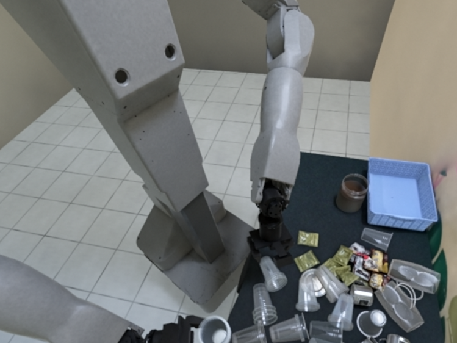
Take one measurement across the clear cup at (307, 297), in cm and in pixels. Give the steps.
Physical size: about 10.1 cm
Endpoints: (307, 276), (307, 311)
Apparent size = 311 - 276 = 35 px
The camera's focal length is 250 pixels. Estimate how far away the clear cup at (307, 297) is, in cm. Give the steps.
Distance = focal length * physical size / apparent size = 250 * 10.1 / 35 = 72.1 cm
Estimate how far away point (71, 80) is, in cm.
60.1
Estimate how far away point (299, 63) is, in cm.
61.7
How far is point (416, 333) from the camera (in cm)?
70.4
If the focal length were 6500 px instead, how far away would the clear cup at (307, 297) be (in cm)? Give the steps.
Distance = focal length * physical size / apparent size = 6500 * 10.1 / 35 = 1875.7 cm
